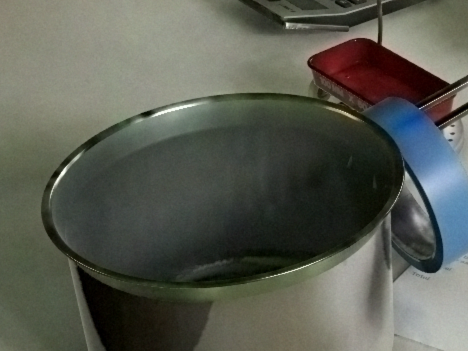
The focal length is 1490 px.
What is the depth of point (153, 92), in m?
1.023
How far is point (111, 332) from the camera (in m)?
0.679
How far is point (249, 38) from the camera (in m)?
1.092
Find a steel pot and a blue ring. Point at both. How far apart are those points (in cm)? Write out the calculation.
Steel pot: pixel (181, 212), depth ≈ 80.1 cm
Blue ring: pixel (462, 226), depth ≈ 75.2 cm
Gap in the image plane ≈ 15.0 cm
Depth gap = 80.1 - 75.2 = 4.9 cm
Distance = √(gap in the image plane² + depth gap²) = √(15.0² + 4.9²) = 15.8 cm
